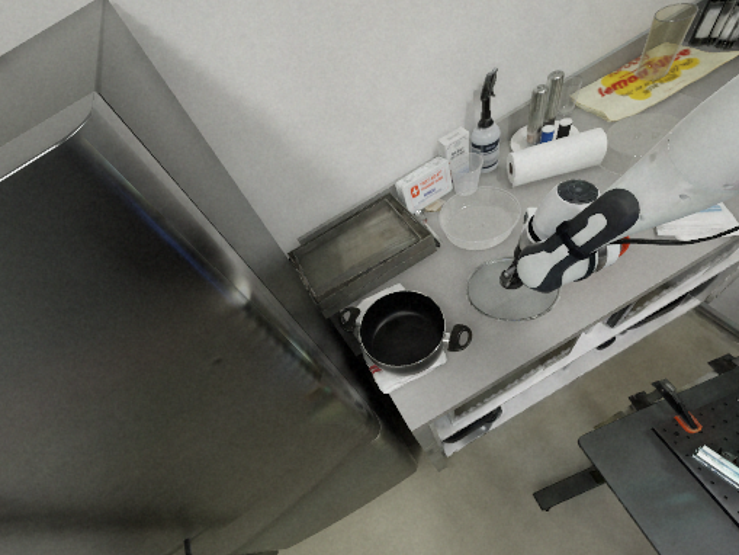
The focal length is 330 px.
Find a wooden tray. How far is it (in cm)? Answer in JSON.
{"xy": [350, 244], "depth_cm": 122.9}
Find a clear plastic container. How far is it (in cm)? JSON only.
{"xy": [492, 208], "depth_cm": 118.3}
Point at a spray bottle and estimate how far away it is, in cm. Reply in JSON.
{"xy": [488, 147], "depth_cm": 119.1}
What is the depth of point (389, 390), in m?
0.96
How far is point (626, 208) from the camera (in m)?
0.45
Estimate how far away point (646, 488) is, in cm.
63.7
